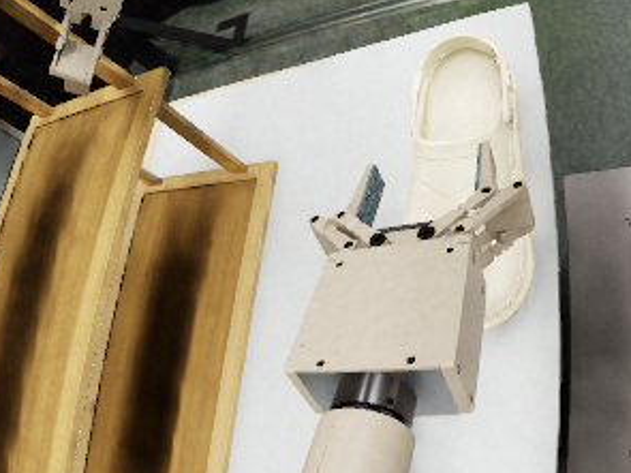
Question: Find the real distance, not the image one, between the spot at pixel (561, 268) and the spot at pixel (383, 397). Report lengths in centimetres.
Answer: approximately 91.2 cm

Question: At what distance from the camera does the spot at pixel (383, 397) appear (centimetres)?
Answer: approximately 22.2 cm

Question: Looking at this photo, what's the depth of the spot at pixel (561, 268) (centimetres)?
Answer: approximately 101.2 cm

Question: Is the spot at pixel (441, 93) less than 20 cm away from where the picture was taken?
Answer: no

